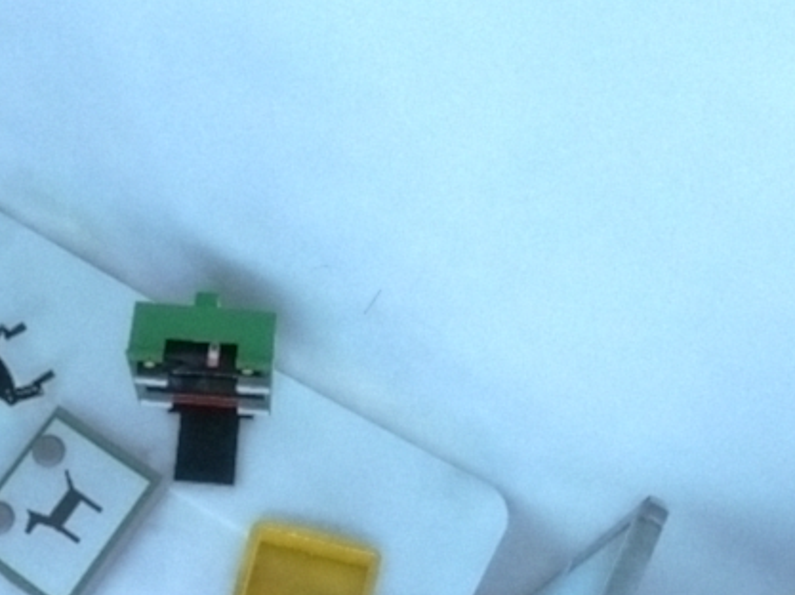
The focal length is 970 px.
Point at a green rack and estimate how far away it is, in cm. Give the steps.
Pixel: (208, 422)
Opposite edges: (133, 383), (272, 392)
Size in the image = √((272 − 133)² + (392 − 383)²) = 139 px
Actual size ≈ 18.7 cm
Depth = focal length × actual size ÷ size in the image = 970 × 18.7 ÷ 139 = 130.5 cm
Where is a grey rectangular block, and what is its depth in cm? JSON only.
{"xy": [35, 506], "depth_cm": 125.5}
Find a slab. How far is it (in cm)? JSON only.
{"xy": [147, 504], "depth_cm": 129.5}
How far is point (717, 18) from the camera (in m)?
0.616
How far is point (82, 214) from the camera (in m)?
1.386
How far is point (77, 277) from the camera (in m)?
1.495
